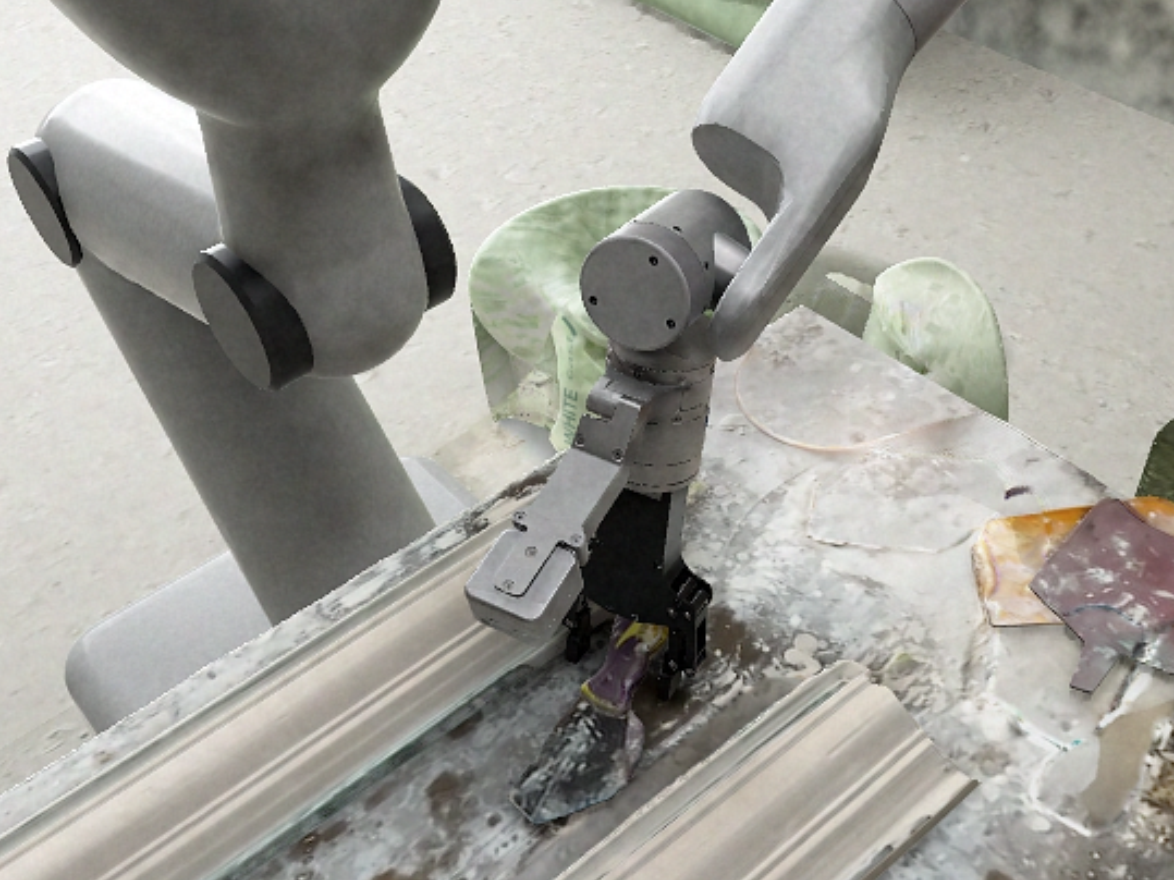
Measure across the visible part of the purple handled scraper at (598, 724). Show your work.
Real size ≈ 4.9 cm
Edge pixels: (570, 707), (642, 751)
Apparent size = sqrt((642 - 570)^2 + (751 - 707)^2) = 84 px
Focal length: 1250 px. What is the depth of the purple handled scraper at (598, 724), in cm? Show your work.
Depth = focal length * real size / apparent size = 1250 * 4.9 / 84 = 72.9 cm
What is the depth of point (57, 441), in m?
1.963
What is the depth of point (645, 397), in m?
0.616
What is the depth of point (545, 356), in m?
1.840
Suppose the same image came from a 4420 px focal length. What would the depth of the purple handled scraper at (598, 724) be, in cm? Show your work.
Depth = focal length * real size / apparent size = 4420 * 4.9 / 84 = 257.8 cm
